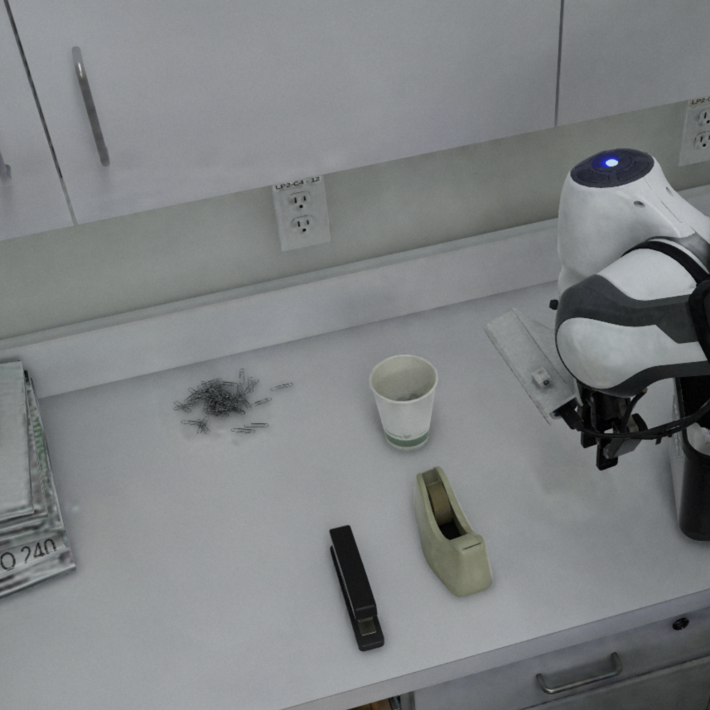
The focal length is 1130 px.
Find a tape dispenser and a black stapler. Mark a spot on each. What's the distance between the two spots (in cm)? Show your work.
Tape dispenser: pixel (432, 506), depth ≈ 135.7 cm
Black stapler: pixel (342, 551), depth ≈ 131.8 cm
Offset across the image ≈ 11.7 cm
Depth offset = 135.7 - 131.8 = 3.9 cm
Total distance = sqrt(offset across the image^2 + depth offset^2) = sqrt(11.7^2 + 3.9^2) = 12.3 cm
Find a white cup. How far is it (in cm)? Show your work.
Position in the image: (406, 374)
Opposite edges: (391, 446), (407, 354)
Apparent size = sqrt((407 - 391)^2 + (446 - 354)^2) = 93 px
Real size ≈ 12.5 cm
Depth = focal length * real size / apparent size = 1130 * 12.5 / 93 = 151.9 cm
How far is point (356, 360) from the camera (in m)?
1.627
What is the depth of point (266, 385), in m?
1.600
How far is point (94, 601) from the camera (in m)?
1.351
